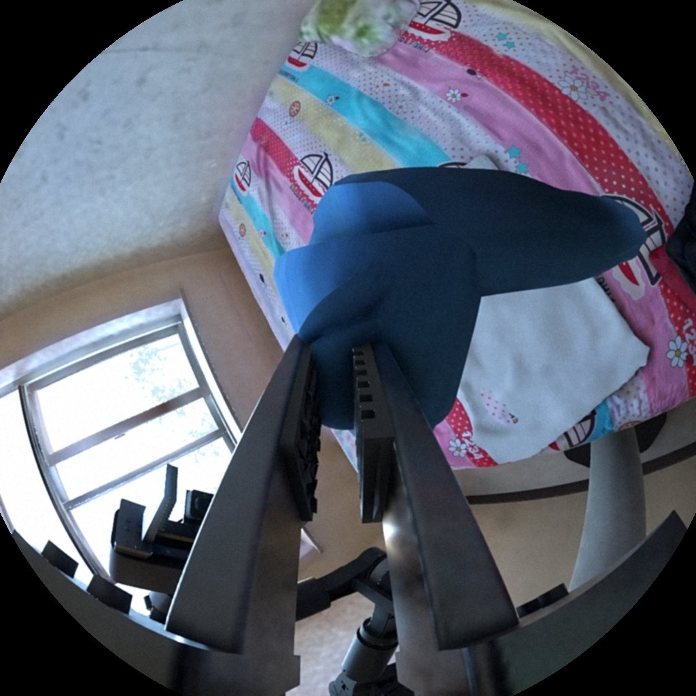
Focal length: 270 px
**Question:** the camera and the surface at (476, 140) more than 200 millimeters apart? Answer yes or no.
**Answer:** Yes.

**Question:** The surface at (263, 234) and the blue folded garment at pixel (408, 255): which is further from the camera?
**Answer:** The surface at (263, 234).

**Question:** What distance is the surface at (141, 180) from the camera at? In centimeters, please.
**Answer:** 73.1 centimeters.

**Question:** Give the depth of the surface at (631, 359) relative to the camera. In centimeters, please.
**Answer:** 28.6 centimeters.

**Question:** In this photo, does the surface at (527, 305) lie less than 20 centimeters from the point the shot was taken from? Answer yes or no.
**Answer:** No.

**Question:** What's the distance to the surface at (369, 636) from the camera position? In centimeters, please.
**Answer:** 25.0 centimeters.

